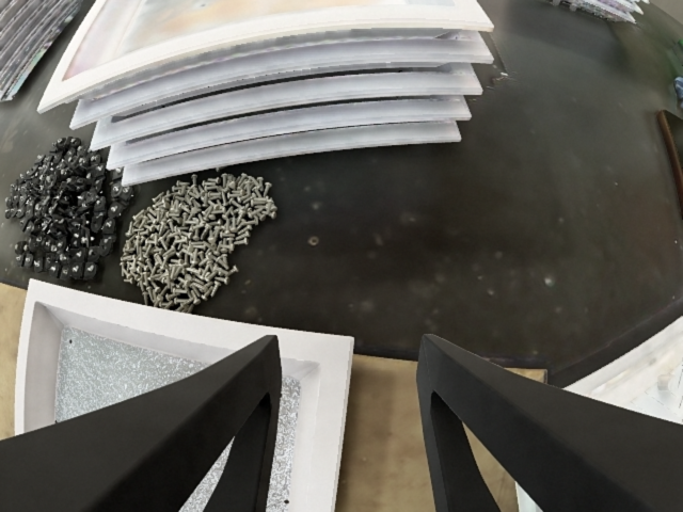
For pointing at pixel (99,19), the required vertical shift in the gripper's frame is up.
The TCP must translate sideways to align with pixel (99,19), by 13.7 centimetres to the left.
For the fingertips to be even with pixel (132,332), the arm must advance 5.7 centimetres.
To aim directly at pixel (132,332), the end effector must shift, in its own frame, down.
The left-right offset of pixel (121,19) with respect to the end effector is 13.3 centimetres to the left.
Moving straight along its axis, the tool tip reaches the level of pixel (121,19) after 11.0 centimetres.
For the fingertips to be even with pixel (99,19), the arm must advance 9.3 centimetres.
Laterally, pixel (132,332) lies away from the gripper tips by 10.9 centimetres to the left.
